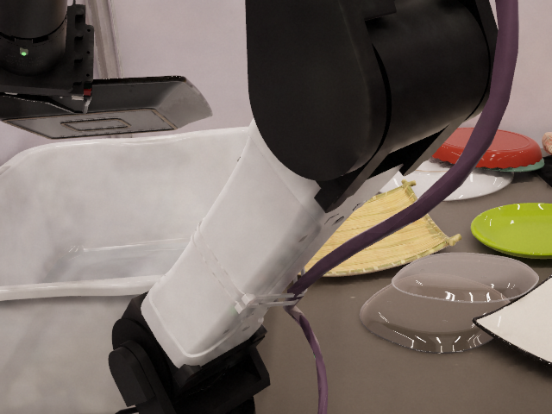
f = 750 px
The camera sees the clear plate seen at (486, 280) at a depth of 0.744 metres.
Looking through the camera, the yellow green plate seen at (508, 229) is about 0.925 metres away.
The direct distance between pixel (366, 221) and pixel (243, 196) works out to 0.634 metres.
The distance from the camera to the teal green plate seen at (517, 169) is 1.069 metres.
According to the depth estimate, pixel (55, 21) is 0.517 metres from the camera.
